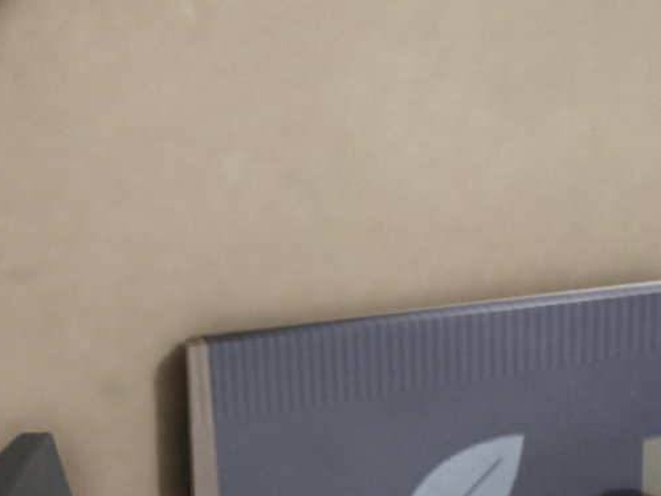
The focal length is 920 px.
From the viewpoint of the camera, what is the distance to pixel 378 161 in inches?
3.94

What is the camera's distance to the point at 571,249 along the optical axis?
0.102 m

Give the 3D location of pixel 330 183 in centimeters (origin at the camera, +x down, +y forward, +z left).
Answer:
(-0.7, 10.1, 0.0)

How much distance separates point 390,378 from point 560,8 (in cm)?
4.4

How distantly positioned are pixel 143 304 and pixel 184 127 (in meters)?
0.021

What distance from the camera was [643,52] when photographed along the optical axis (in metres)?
0.096

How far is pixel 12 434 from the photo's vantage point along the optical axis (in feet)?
0.360

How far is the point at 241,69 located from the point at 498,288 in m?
0.037

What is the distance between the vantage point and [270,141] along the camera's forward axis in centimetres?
10.0

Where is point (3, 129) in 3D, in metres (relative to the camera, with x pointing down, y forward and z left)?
(-0.013, 0.101, 0.036)

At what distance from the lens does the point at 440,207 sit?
10.1 centimetres

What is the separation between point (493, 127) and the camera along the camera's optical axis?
9.9 cm

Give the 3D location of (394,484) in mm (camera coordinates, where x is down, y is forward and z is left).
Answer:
(27, 105, -7)

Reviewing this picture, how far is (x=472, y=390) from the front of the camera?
102mm

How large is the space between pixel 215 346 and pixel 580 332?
40 millimetres

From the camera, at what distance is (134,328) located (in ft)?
0.347

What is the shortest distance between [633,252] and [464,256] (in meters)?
0.019

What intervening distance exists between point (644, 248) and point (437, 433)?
0.102ft
